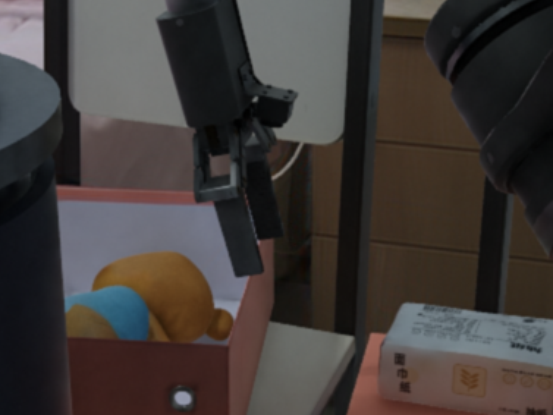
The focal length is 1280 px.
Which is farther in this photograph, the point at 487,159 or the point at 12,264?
the point at 487,159

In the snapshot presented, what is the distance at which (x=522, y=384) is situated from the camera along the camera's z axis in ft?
3.186

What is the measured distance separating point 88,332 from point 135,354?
0.133 m

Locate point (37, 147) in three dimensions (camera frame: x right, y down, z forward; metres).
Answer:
(-0.086, -0.022, 0.462)

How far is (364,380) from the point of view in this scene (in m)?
1.048

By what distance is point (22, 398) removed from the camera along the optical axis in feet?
1.592

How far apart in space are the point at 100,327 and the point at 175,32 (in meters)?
0.290

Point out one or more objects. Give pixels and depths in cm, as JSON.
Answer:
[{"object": "white tissue pack", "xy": [446, 352], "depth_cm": 98.3}]

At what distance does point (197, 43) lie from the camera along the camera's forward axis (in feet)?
2.893

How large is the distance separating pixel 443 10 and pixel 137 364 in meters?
0.463

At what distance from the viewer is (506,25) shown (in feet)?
1.767

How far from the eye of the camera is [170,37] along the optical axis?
884 mm

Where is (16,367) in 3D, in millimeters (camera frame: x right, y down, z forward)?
(-97, 60, 478)

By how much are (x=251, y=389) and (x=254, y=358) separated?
2.7 cm

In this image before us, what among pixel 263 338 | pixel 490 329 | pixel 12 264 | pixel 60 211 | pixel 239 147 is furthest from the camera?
pixel 60 211

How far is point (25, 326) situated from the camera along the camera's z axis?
479mm

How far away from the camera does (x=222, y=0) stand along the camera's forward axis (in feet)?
2.975

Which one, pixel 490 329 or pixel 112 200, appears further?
pixel 112 200
